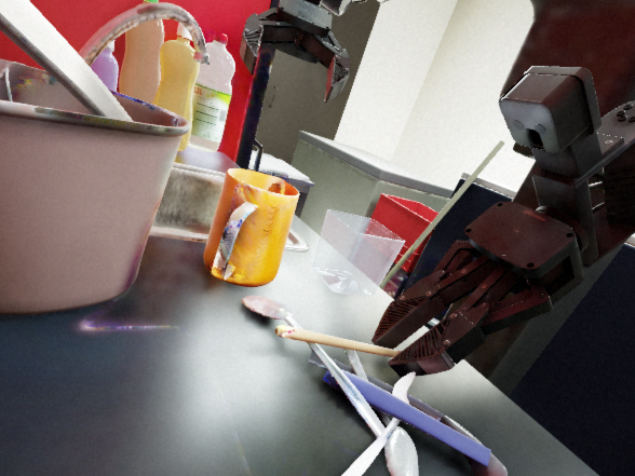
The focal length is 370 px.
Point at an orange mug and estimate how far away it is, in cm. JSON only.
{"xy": [256, 258], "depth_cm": 37.2}
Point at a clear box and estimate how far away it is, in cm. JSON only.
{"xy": [352, 266], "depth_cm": 43.2}
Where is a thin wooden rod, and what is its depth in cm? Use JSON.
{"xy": [343, 344], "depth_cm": 31.2}
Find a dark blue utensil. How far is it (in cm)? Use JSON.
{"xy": [380, 404], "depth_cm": 27.6}
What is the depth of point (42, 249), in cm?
22.6
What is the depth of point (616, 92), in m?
0.45
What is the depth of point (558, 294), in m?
0.30
